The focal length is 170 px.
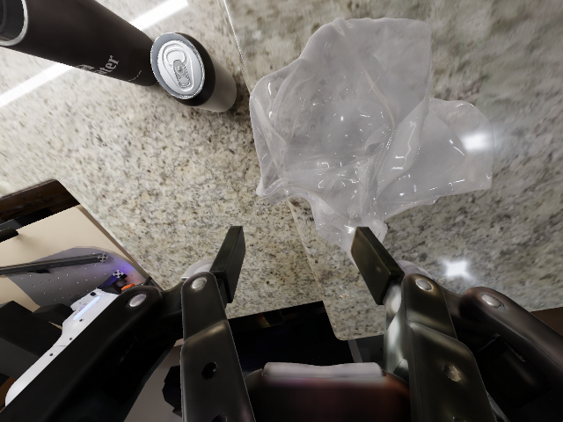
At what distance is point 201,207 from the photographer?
38.7 centimetres

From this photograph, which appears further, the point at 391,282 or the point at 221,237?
the point at 221,237

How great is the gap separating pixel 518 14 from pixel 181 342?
3.865 feet

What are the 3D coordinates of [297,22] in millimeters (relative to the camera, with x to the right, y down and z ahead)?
(16, -183, 163)

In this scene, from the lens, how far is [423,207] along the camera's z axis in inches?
9.85

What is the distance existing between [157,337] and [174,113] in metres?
0.359

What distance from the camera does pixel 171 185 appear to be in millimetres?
365

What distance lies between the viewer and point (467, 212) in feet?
0.828

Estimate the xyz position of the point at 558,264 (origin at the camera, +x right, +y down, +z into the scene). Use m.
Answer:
(0.486, 0.093, 0.295)

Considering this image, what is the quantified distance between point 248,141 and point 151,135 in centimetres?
18.4

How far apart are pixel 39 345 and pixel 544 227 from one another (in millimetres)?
1485

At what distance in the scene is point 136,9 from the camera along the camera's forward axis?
9.58 inches

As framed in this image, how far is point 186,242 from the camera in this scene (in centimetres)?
43.3

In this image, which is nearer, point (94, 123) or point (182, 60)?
point (182, 60)

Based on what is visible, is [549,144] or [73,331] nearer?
[549,144]

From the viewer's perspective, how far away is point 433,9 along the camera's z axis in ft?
0.518

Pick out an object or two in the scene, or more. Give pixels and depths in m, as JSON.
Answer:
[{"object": "black can", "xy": [198, 75], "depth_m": 0.181}]

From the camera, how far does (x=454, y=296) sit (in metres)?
0.063
